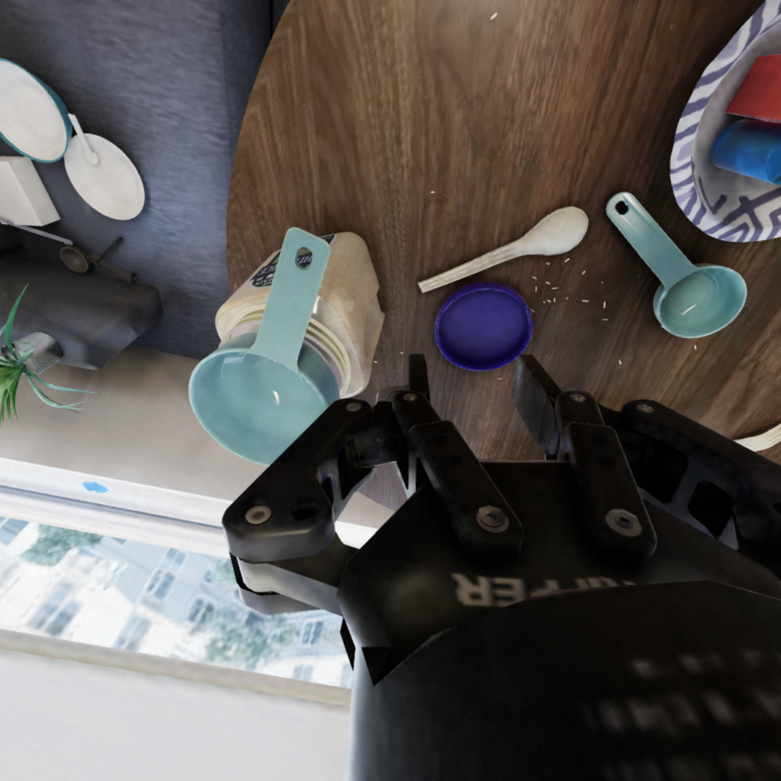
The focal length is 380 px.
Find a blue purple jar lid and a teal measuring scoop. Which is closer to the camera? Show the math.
Blue purple jar lid: at (469, 320), depth ≈ 38.0 cm
Teal measuring scoop: at (709, 287), depth ≈ 33.1 cm
Compare the depths: 33.1 < 38.0
Closer: teal measuring scoop
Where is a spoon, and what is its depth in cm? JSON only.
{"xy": [545, 239], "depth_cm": 31.5}
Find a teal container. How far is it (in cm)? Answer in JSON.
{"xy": [240, 412], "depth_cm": 27.4}
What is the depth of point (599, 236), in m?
0.32
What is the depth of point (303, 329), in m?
0.20
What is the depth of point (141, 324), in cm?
107.9
